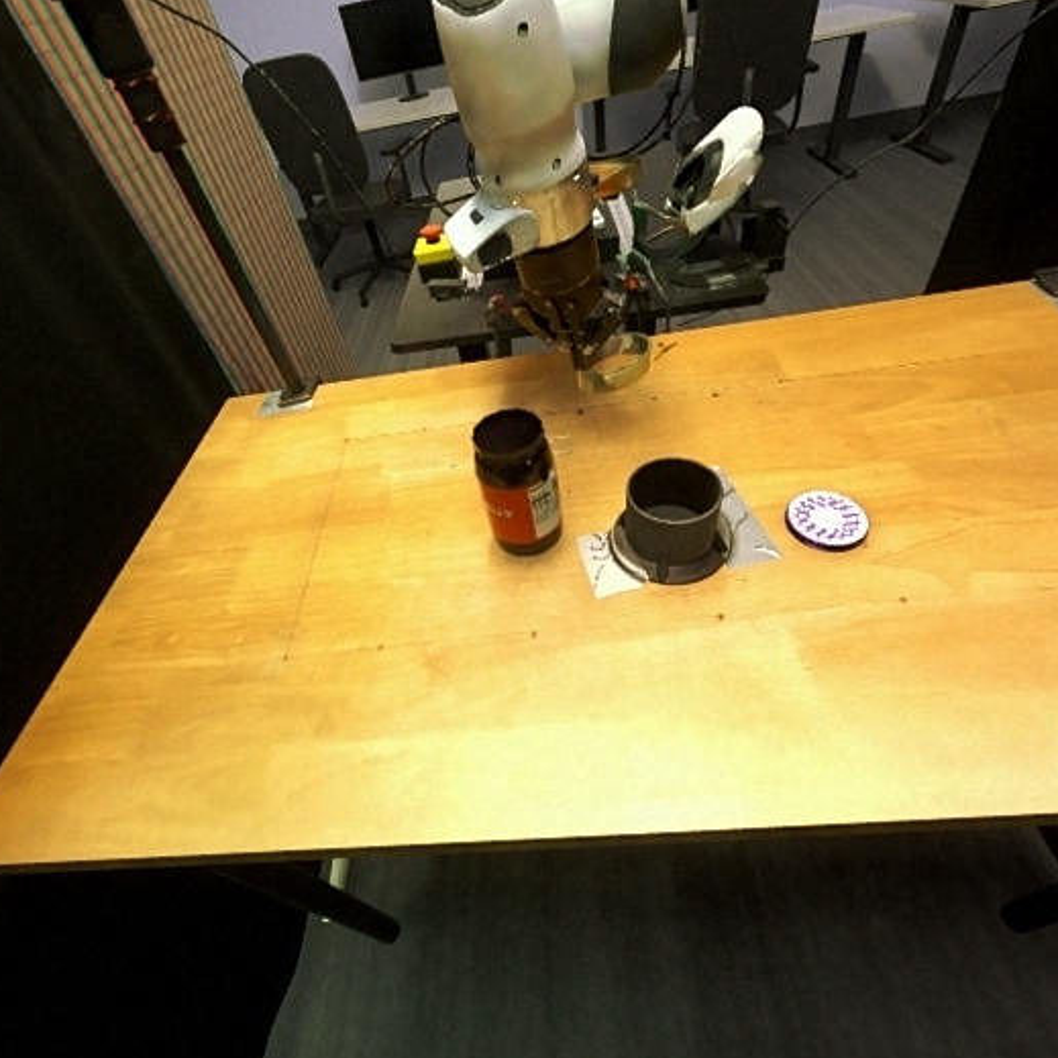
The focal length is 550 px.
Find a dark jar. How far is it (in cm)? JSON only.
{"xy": [533, 480], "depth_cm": 45.3}
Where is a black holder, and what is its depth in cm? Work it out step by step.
Position in the image: (675, 504)
Edge pixels: (665, 456), (673, 584)
Apparent size = sqrt((673 - 665)^2 + (584 - 456)^2) = 128 px
Real size ≈ 11.3 cm
Distance from the camera = focal length * real size / apparent size = 550 * 11.3 / 128 = 48.6 cm
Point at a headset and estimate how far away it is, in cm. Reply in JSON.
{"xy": [724, 170], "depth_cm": 79.6}
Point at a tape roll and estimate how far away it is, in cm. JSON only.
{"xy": [612, 347], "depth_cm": 63.2}
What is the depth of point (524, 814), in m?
0.369
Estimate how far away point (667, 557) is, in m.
0.468
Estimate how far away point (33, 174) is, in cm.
59.0
